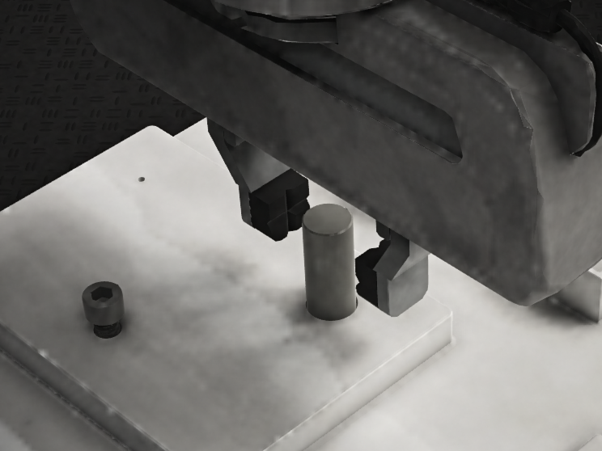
What's the depth of the grey peg at (332, 233) in this frame? Measure in cm. Round it. Don't use digits. Answer: Fifty-eight centimetres.
Could you figure out which of the surface at (165, 228) and the surface at (304, 132) is farther away? Answer: The surface at (165, 228).
Which is closest to the camera between the surface at (417, 159) and the grey hex socket fastener at (105, 314)? Answer: The surface at (417, 159).
